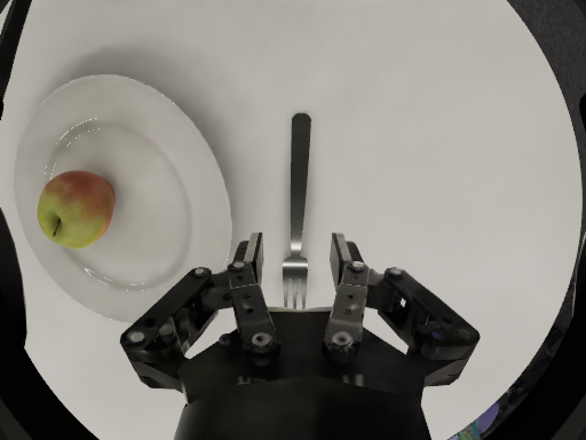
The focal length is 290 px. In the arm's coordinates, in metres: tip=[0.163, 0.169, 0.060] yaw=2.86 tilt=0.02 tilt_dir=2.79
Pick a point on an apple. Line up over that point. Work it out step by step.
Apple: at (84, 202)
Going straight down, the gripper lands at: (294, 205)
Gap right in the image ≈ -0.163 m
Gap up in the image ≈ 0.028 m
Image right, in the arm's axes = (cos(yaw), sin(yaw)) = (cos(2.86), sin(2.86)) = (-0.961, 0.278)
Image up, in the arm's axes = (-sin(yaw), cos(yaw)) = (-0.278, -0.961)
Move = gap right * image right + gap up * image up = -0.163 * (-0.961, 0.278) + 0.028 * (-0.278, -0.961) = (0.149, -0.072) m
Goal = tip + move = (0.163, 0.169) + (0.149, -0.072) = (0.312, 0.097) m
Distance to move = sqrt(0.149^2 + (-0.072)^2) = 0.165 m
Lined up before the move (within 0.02 m)? 0.165 >= 0.02, so no
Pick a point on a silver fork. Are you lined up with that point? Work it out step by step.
Silver fork: at (300, 268)
Going straight down, the gripper lands at: (294, 205)
Gap right in the image ≈ 0.006 m
Gap up in the image ≈ -0.068 m
Image right, in the arm's axes = (cos(yaw), sin(yaw)) = (cos(2.86), sin(2.86)) = (-0.961, 0.278)
Image up, in the arm's axes = (-sin(yaw), cos(yaw)) = (-0.278, -0.961)
Move = gap right * image right + gap up * image up = 0.006 * (-0.961, 0.278) + (-0.068) * (-0.278, -0.961) = (0.013, 0.067) m
Goal = tip + move = (0.163, 0.169) + (0.013, 0.067) = (0.176, 0.236) m
Distance to move = sqrt(0.013^2 + 0.067^2) = 0.068 m
Lined up (within 0.02 m)? 0.068 >= 0.02, so no
